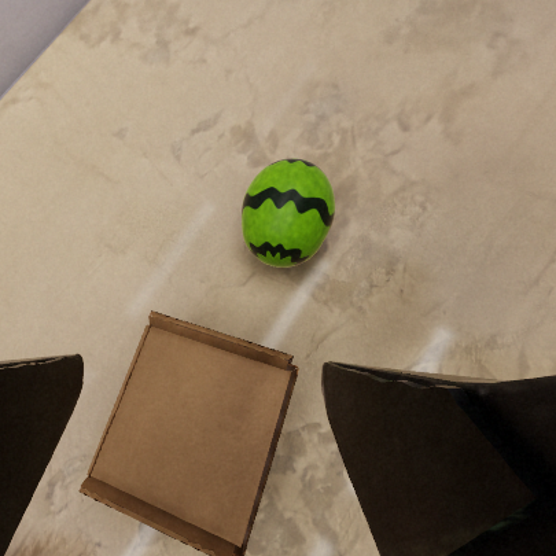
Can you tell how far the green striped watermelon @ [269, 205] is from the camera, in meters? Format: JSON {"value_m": 0.24}
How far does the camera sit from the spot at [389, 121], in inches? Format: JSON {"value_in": 14}
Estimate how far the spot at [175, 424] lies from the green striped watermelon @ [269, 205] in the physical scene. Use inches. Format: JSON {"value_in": 6}
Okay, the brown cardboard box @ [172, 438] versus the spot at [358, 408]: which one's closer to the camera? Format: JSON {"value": "spot at [358, 408]"}
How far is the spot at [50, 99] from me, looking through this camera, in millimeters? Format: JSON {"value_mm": 363}
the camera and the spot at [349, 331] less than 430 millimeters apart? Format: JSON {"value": true}
